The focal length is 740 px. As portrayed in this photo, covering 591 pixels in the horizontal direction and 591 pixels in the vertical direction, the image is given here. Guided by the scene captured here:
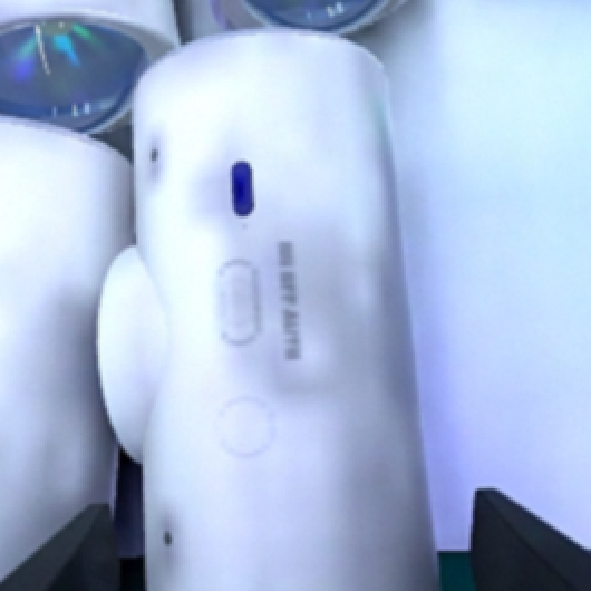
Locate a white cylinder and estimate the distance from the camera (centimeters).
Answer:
(262,498), 10.4 centimeters

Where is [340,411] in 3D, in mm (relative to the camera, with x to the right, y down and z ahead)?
(6, 17, 108)

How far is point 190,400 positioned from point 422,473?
38 mm

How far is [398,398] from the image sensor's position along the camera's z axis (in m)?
0.115

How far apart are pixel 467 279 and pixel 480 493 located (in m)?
0.063

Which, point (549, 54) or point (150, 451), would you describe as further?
point (549, 54)

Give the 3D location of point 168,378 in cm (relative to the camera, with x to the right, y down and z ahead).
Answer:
(-2.0, 1.3, 11.3)

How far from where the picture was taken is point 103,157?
0.125 m

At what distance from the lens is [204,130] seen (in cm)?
11.6

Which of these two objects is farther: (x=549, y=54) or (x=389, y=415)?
(x=549, y=54)

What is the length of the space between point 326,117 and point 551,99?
0.243ft

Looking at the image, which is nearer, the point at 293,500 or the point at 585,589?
the point at 585,589

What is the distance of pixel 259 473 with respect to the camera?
0.343 feet

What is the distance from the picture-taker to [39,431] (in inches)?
4.34

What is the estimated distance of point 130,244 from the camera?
0.438ft

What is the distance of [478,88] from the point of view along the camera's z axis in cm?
16.9

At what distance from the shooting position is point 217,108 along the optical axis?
116 millimetres

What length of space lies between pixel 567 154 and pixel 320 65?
0.073 m
